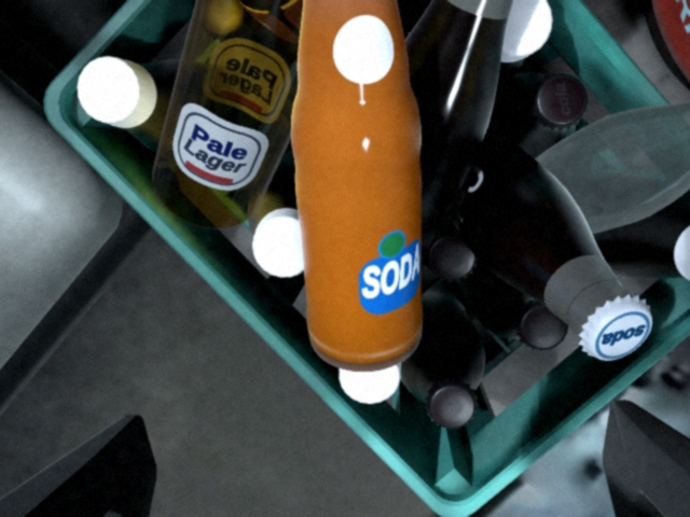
The orange drink bottle seen at (375, 303) — depth, in metres? 0.280 meters.
what is distance between the orange drink bottle seen at (375, 303) and the spot at (532, 501)
Measure in metres. 0.406 meters.
Looking at this photo, what's the depth of the spot at (494, 318), in metres? 0.408 meters.
What depth does the camera see the spot at (521, 326) at, in metres? 0.359 meters.
Camera-to-spot at (463, 488) range, in metres? 0.361 meters.
Given the spot at (119, 393) and the spot at (70, 221), return the one closer to the camera. The spot at (70, 221).
How far from the camera would you say the spot at (260, 408) is, in metres? 0.625 meters.
